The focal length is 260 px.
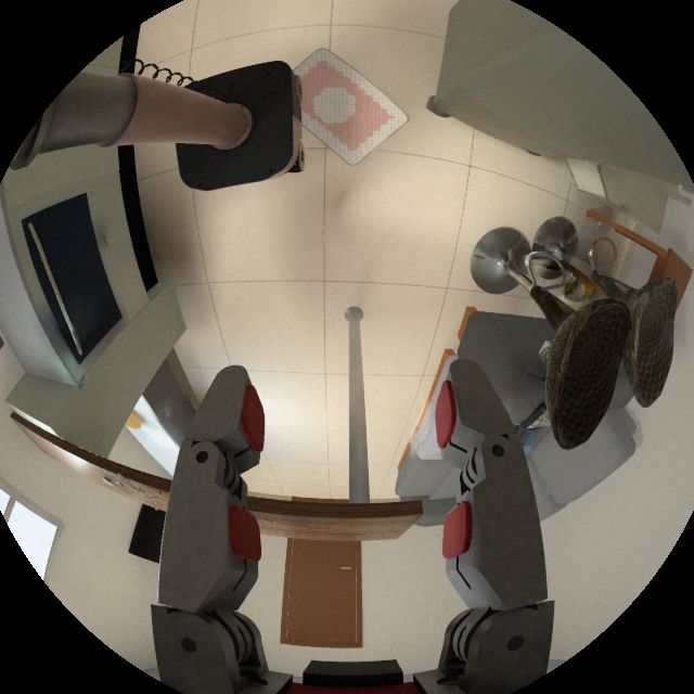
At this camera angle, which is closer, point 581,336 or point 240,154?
point 581,336

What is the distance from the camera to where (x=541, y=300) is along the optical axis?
0.873 m

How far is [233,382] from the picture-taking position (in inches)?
5.03

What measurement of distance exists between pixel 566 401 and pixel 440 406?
995mm

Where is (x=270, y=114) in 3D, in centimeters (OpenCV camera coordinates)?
(-27.0, -82.1, 65.0)

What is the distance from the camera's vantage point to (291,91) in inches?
23.51

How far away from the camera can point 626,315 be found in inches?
20.77

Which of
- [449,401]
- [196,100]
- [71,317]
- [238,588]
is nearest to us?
[238,588]

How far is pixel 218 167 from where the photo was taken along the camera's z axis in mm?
760

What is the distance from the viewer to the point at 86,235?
1.974 feet

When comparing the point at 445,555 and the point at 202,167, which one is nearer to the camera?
the point at 445,555

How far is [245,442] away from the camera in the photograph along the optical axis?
113 mm

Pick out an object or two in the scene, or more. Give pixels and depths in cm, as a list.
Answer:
- oven door [76, 253]: 57.2 cm

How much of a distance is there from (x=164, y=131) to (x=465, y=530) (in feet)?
2.399

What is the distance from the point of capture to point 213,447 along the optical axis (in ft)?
0.314

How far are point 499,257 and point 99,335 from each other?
1.923 meters

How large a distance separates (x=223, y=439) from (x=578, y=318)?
2.818ft

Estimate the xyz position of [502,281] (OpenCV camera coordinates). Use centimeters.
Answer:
(87.0, -36.7, 127.0)
